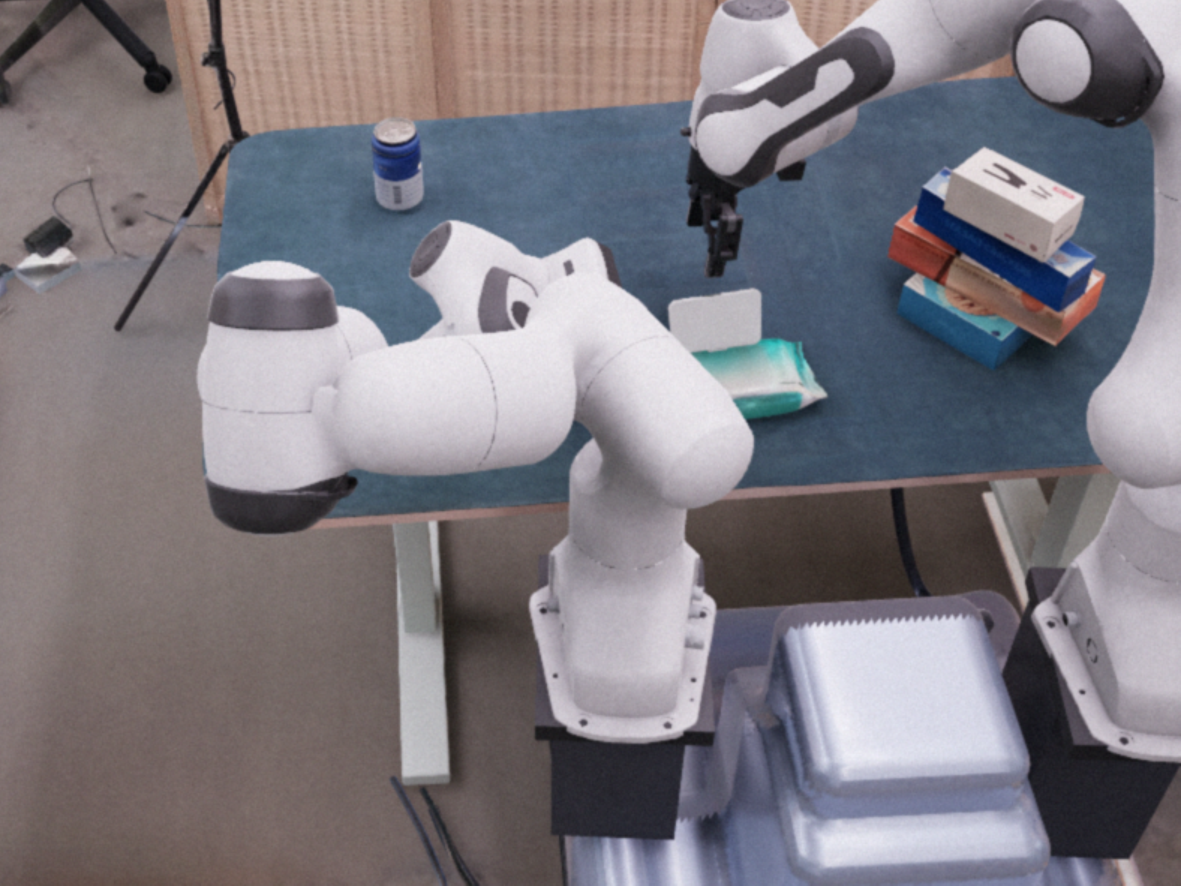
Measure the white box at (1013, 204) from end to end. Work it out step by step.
Physical size ≈ 14.8 cm
Opposite edges: (951, 173), (1073, 234)
Size in the image = √((1073 - 951)² + (234 - 173)²) = 136 px
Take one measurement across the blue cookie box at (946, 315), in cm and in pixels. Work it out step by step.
Physical size ≈ 14.2 cm
Opposite edges: (902, 291), (1012, 352)
Size in the image = √((1012 - 902)² + (352 - 291)²) = 126 px
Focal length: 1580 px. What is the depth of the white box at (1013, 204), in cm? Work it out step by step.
Distance from the camera = focal length · physical size / size in the image = 1580 · 14.8 / 136 = 171.9 cm
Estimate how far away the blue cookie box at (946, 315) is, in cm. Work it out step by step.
Distance from the camera = focal length · physical size / size in the image = 1580 · 14.2 / 126 = 178.1 cm
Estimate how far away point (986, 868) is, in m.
1.476
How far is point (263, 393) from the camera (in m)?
1.210
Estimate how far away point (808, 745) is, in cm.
149.1
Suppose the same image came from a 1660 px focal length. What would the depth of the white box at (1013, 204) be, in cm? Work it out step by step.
Distance from the camera = focal length · physical size / size in the image = 1660 · 14.8 / 136 = 180.6 cm
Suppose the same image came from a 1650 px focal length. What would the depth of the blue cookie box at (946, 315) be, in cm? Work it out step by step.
Distance from the camera = focal length · physical size / size in the image = 1650 · 14.2 / 126 = 186.0 cm
